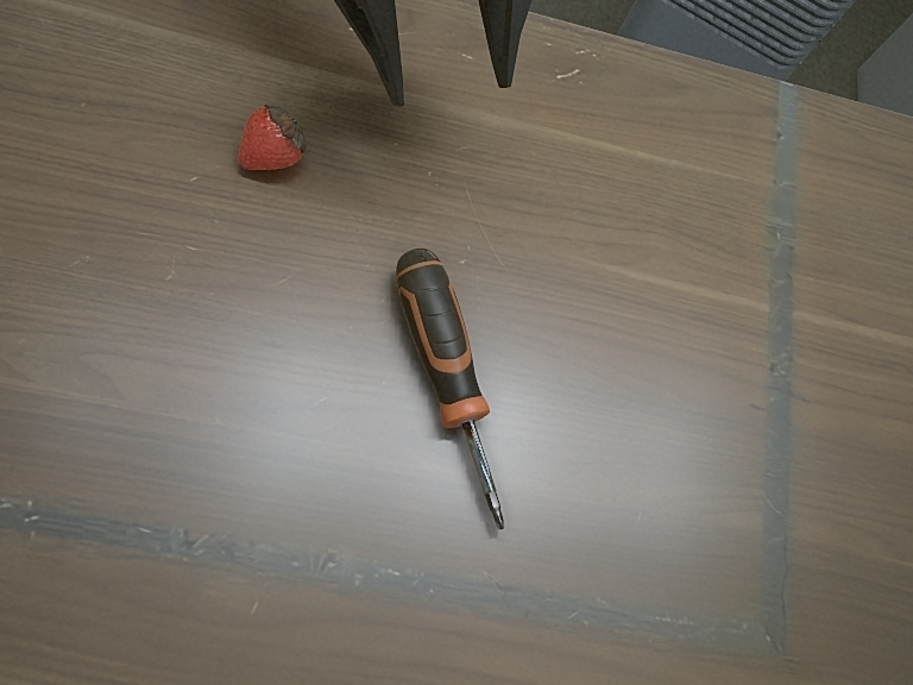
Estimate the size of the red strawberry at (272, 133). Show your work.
Physical span ~ 4.3 cm
Endpoints: (272, 104), (272, 168)
Apparent span = 168 - 104 = 64 px
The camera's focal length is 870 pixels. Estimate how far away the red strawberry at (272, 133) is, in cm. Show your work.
Distance = focal length * physical span / apparent span = 870 * 4.3 / 64 = 58.5 cm
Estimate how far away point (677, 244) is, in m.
0.668
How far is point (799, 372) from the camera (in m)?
0.650
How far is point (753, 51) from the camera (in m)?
1.326
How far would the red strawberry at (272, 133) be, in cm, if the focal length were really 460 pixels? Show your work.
Distance = focal length * physical span / apparent span = 460 * 4.3 / 64 = 30.9 cm
